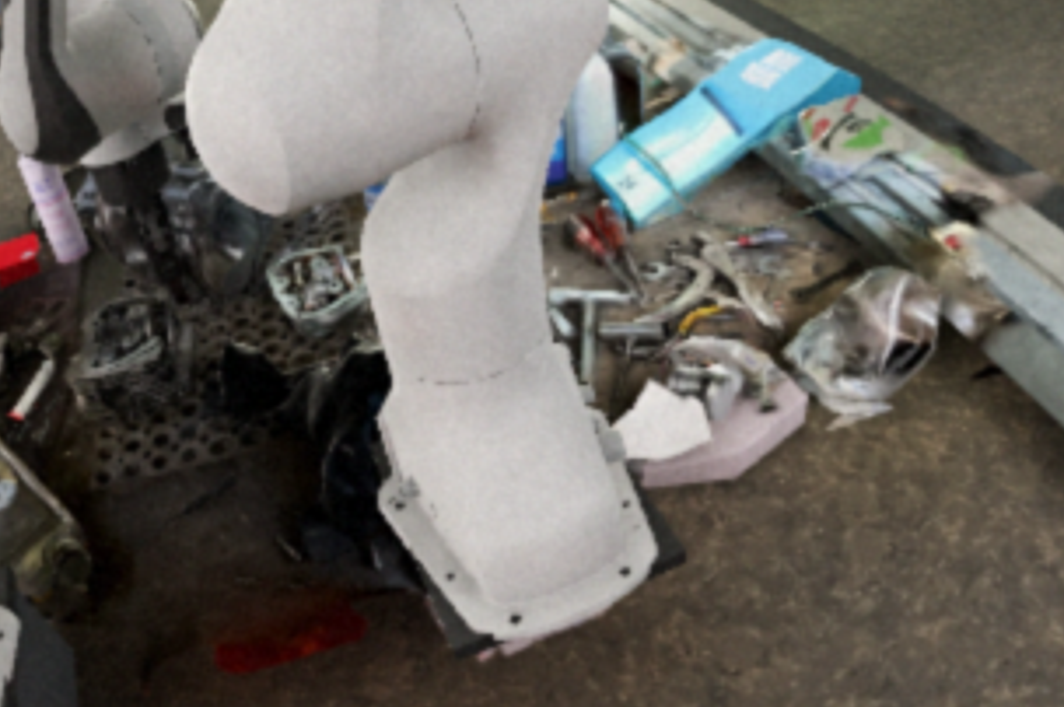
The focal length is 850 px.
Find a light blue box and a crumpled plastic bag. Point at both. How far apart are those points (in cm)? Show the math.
Light blue box: at (789, 78), depth ≈ 114.6 cm
Crumpled plastic bag: at (876, 327), depth ≈ 84.9 cm
Gap across the image ≈ 32.1 cm
Depth gap = 114.6 - 84.9 = 29.7 cm
Distance = √(gap across the image² + depth gap²) = √(32.1² + 29.7²) = 43.7 cm
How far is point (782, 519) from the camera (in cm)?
74.0
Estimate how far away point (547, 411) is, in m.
0.54
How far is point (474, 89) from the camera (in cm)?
41.4
